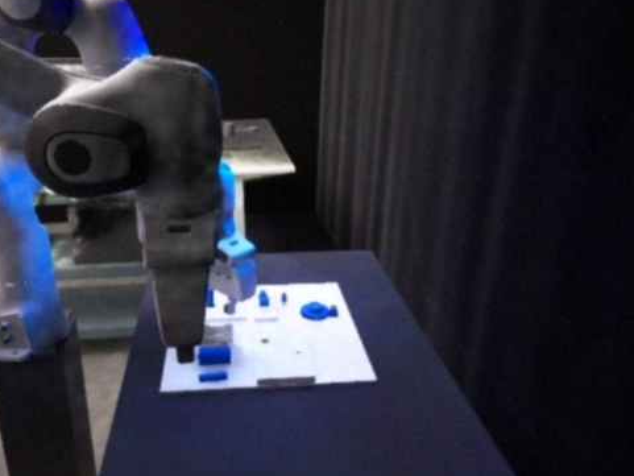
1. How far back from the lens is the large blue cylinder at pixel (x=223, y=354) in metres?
About 1.032 meters
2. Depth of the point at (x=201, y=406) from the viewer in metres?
About 0.946 meters
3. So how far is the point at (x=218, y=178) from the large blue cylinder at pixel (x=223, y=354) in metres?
About 0.559 meters
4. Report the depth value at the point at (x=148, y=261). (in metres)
About 0.491 meters
